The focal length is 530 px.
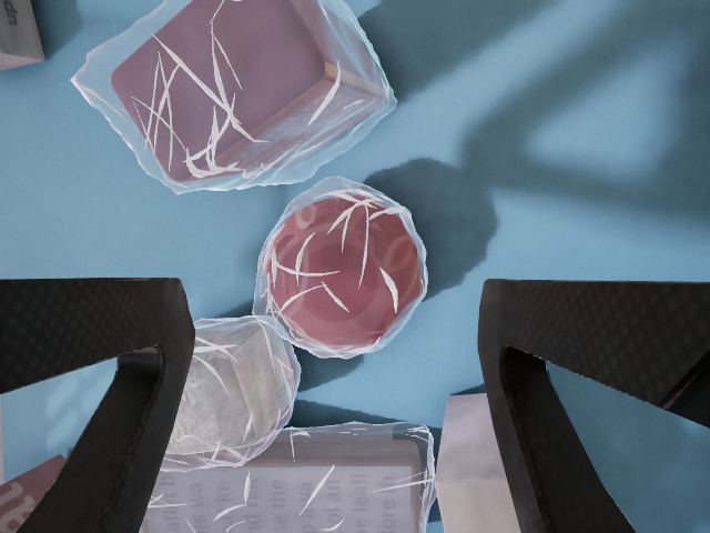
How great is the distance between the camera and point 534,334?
64 mm

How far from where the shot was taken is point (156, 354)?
0.255ft

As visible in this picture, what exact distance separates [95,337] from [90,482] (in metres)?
0.021

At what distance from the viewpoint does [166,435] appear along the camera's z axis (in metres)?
0.079

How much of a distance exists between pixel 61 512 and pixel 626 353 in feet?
0.212

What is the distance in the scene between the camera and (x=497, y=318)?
0.260 ft

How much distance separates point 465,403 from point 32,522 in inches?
4.18

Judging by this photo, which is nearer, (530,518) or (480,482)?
(530,518)

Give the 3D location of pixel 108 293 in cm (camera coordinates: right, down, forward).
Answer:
(-2.9, 0.3, 6.1)

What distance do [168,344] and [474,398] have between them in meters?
0.093

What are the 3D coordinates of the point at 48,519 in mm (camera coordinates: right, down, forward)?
(-36, 30, 62)

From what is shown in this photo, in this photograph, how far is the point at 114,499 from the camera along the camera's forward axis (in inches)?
2.53

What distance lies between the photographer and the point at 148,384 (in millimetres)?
76

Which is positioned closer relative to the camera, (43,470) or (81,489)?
(81,489)

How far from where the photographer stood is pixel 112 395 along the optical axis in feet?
0.246

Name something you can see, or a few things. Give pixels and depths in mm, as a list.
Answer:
- pink box (305, 92): 81 mm

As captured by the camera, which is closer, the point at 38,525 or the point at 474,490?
the point at 38,525

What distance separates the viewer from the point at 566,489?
0.065 metres
